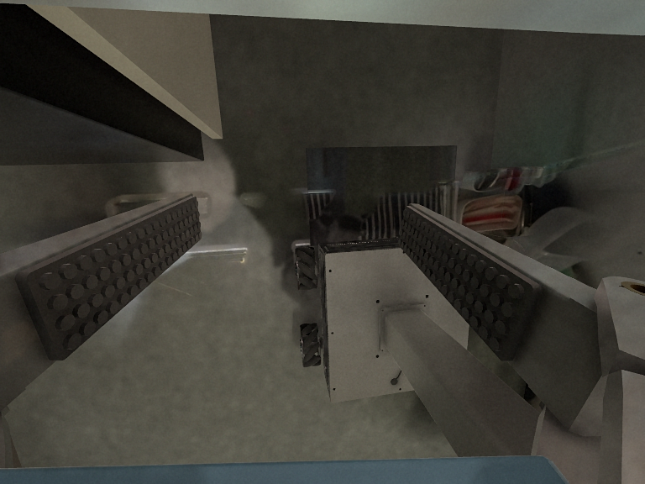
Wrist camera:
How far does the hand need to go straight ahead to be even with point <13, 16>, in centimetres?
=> 24.5 centimetres
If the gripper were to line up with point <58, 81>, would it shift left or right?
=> left
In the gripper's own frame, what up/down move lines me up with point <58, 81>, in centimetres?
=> 11.2 centimetres up
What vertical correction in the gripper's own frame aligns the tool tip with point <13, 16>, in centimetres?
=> 16.9 centimetres up
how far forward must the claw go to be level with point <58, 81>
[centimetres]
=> 28.1 centimetres
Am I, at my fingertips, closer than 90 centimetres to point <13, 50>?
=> yes
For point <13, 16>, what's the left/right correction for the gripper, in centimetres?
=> 32.7 centimetres left
